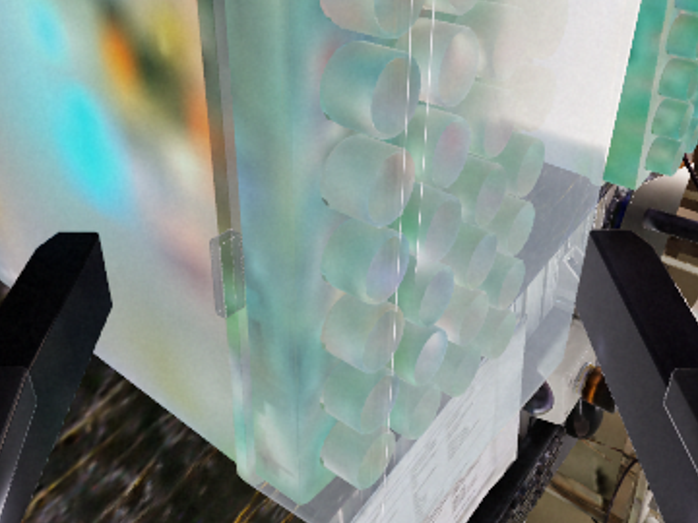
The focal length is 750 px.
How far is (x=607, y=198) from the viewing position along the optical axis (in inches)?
29.87

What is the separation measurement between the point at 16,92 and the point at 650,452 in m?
0.15

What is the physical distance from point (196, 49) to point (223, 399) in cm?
7.8

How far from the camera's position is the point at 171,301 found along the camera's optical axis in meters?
0.16

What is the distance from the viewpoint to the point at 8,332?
0.10 meters

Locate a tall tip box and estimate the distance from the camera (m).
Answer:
[336, 330], 0.126 m

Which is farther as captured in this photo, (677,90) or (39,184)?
(677,90)

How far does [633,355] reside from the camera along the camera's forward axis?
0.11 m

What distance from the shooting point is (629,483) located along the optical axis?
177.3cm

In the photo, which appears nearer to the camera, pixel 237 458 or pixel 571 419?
pixel 237 458

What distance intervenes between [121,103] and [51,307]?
1.91 inches

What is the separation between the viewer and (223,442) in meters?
0.17

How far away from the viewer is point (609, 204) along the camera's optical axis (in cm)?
75.7

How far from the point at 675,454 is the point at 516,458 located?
0.74m

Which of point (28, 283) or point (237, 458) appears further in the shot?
point (237, 458)

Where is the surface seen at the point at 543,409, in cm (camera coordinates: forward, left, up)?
(73.0, -18.7, -14.1)

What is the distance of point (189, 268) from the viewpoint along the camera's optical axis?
0.15 metres

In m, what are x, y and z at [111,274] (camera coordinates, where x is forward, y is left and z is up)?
(0.173, 0.055, -0.003)
